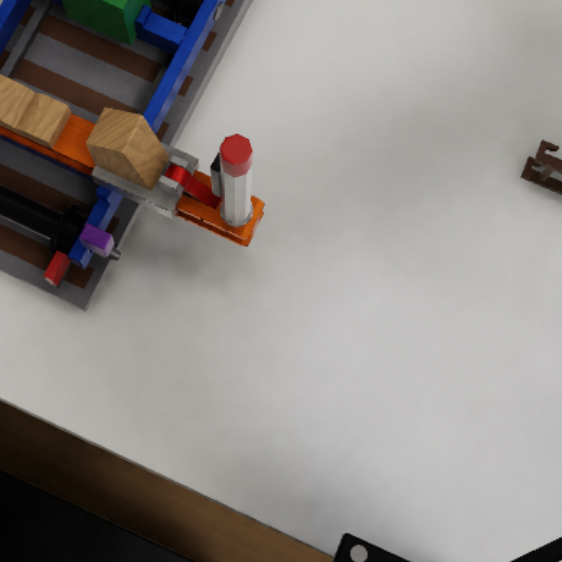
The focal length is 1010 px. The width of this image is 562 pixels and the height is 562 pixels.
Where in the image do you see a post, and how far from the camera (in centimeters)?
(235, 183), 47.5 centimeters

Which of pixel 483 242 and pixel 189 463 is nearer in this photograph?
pixel 189 463

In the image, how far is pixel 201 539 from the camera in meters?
1.298

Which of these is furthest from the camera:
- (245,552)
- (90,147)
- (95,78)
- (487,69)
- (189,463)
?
(245,552)

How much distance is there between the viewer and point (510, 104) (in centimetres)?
65.9

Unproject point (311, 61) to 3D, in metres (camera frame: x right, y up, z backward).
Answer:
(0.020, 0.144, -0.657)

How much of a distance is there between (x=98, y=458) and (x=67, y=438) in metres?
0.050

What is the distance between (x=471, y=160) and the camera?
25.45 inches

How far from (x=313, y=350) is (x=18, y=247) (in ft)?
0.620

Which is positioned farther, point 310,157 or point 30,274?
point 310,157

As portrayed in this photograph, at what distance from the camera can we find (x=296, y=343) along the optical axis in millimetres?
607

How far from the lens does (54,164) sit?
61.2 cm

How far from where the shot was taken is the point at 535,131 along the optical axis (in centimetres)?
65.5

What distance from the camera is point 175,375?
59.6 cm

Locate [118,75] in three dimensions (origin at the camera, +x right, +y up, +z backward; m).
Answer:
(-0.102, 0.129, -0.625)

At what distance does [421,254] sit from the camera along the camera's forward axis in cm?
62.7

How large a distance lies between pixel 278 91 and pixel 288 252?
109 mm

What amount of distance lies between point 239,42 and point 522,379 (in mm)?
278
